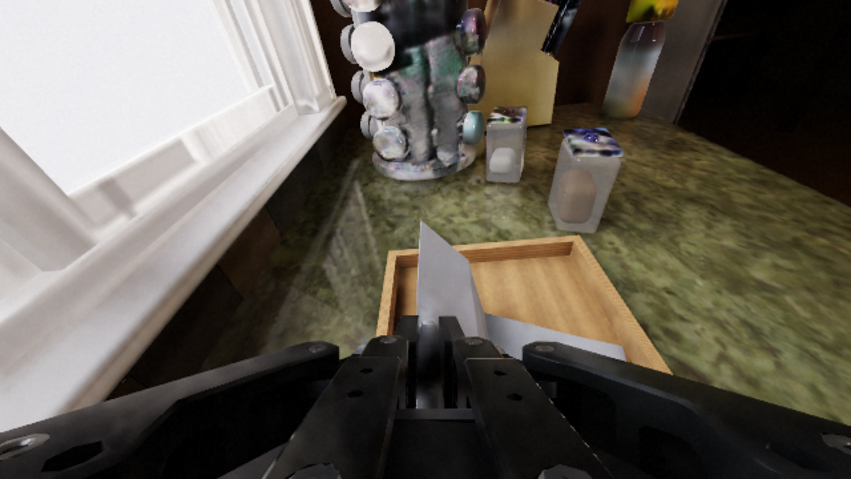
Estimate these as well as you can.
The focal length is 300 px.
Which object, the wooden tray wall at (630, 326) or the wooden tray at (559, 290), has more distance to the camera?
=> The wooden tray is the farther one.
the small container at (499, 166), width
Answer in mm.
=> 48 millimeters or so.
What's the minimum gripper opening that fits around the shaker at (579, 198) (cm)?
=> Probably around 6.1 centimeters.
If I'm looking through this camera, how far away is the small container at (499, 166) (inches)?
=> The depth is 15.7 inches.
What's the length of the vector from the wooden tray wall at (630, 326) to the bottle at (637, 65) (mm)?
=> I get 515 millimeters.
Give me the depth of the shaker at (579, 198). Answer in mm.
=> About 289 millimeters.
